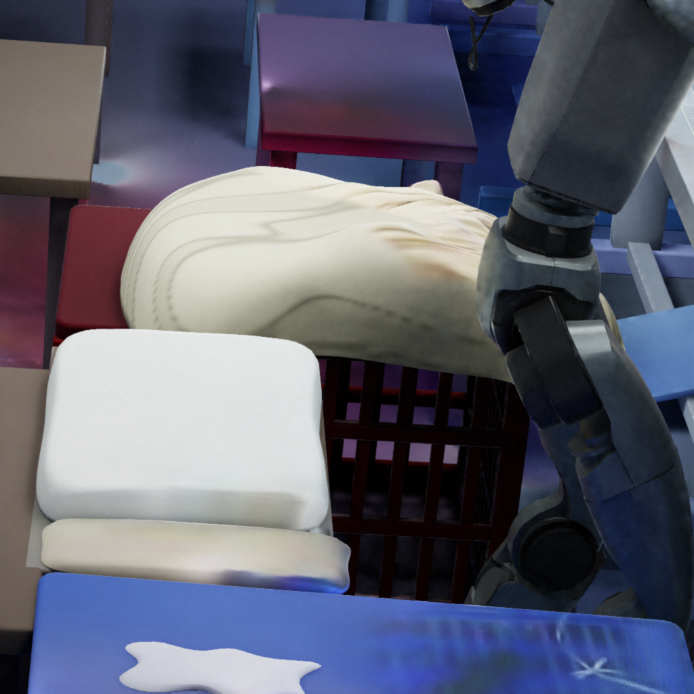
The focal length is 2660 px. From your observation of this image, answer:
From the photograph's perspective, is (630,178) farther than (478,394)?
No

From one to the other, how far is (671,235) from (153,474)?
7.385 ft

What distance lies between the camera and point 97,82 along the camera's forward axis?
156.85 inches

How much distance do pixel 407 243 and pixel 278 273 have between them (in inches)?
6.26

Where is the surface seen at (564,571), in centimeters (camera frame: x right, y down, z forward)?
(24.1, 24.9, 295.2)

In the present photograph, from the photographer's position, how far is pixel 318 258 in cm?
320.2

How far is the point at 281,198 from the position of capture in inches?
131.59

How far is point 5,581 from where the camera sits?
8.542ft

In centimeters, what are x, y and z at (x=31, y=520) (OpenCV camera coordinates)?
(-32.2, 17.8, 272.1)

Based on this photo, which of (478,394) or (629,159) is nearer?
(629,159)

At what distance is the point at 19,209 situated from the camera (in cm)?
466.7

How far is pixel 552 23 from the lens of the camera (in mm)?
2650

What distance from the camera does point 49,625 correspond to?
2.523 meters

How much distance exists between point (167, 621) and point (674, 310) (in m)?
1.901

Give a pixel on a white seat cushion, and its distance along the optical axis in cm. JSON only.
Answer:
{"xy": [106, 452], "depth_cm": 277.9}

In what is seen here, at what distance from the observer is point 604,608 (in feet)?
8.992

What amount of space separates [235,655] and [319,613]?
0.126 meters

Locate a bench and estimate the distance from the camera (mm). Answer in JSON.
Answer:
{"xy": [35, 549], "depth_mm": 2666}

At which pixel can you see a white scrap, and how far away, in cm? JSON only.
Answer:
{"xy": [150, 676], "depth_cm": 244.4}

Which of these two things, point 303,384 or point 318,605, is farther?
point 303,384
